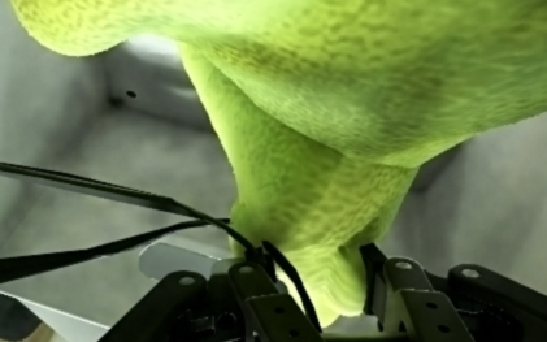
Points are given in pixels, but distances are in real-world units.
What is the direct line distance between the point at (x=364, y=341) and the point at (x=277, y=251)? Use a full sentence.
The distance of the point at (x=364, y=341) from the point at (x=277, y=251) is about 52 millimetres.
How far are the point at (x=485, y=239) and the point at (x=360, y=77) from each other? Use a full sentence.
Between the point at (x=485, y=239) and the point at (x=360, y=77), the distance is 178 millimetres.
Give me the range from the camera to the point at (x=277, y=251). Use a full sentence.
The z-distance from the camera to the point at (x=277, y=251) is 141 millimetres.
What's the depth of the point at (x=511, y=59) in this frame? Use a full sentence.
The camera is separated from the point at (x=511, y=59) by 73 millimetres.
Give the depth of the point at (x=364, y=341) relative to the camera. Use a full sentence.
The camera sees the point at (x=364, y=341) at a depth of 95 millimetres.
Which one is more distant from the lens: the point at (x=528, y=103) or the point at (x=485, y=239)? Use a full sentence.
Of the point at (x=528, y=103) and the point at (x=485, y=239), the one sitting further away is the point at (x=485, y=239).
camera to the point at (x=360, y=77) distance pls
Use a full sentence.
Along the camera's viewing axis, the point at (x=360, y=77) is 80 millimetres out.
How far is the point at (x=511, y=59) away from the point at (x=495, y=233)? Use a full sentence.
From the point at (x=511, y=59) to the point at (x=495, y=233) it is 166 millimetres.
